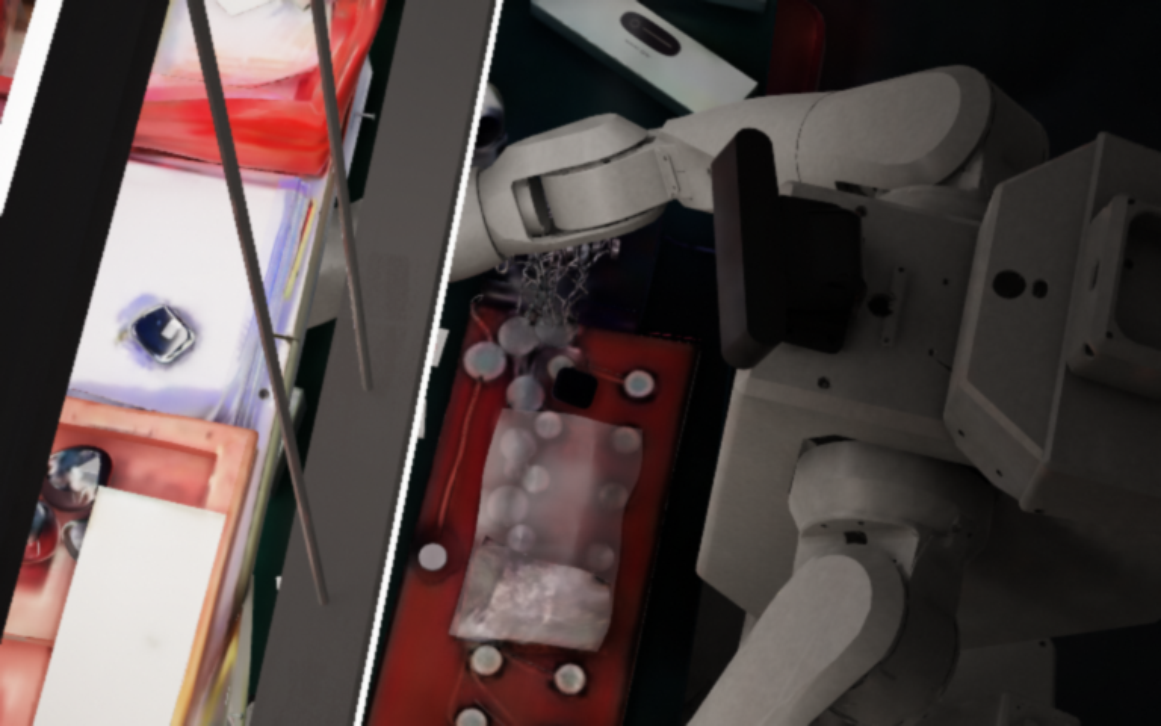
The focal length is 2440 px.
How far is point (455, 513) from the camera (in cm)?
259.2
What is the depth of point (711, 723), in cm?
182.1
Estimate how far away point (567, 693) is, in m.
2.506
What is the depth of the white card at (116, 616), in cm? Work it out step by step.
Actual size ≈ 10.3 cm
Edge pixels: (66, 603), (193, 637)
Apparent size = √((193 − 66)² + (637 − 603)²) = 131 px
Depth = focal length × actual size ÷ apparent size = 2440 × 10.3 ÷ 131 = 191.8 cm
